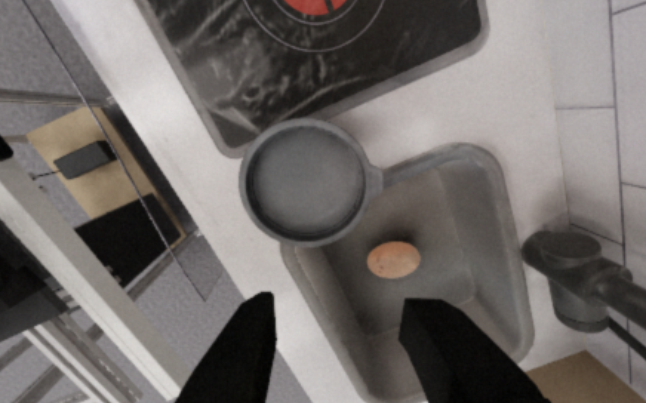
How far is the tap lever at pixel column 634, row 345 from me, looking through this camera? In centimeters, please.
17.2 cm

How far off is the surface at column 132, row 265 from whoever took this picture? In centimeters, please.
59.1 cm

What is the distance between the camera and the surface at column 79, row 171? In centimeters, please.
67.2 cm

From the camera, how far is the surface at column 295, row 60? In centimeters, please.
14.7 cm

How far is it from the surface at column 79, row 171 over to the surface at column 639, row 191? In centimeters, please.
101.0 cm

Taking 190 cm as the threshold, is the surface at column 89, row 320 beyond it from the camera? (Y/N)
N

